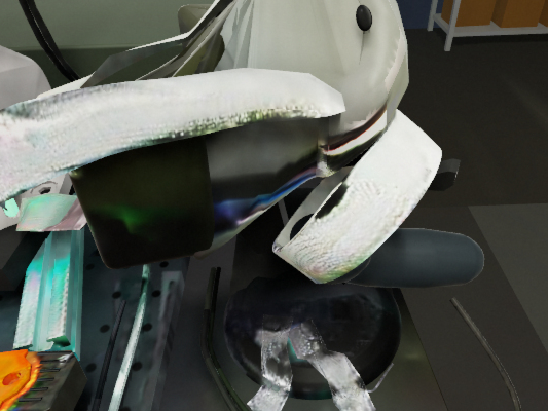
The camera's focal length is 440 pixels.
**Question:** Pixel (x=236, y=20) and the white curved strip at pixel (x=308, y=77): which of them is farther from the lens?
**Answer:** pixel (x=236, y=20)

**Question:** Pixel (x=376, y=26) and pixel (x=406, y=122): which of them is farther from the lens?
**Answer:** pixel (x=406, y=122)

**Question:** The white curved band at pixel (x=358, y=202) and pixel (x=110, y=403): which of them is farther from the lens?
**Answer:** pixel (x=110, y=403)

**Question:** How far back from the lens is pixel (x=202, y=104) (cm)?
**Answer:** 14.9 cm

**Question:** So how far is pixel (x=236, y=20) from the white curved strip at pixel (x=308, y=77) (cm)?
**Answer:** 5.5 cm

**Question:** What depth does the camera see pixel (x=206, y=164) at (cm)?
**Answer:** 17.4 cm

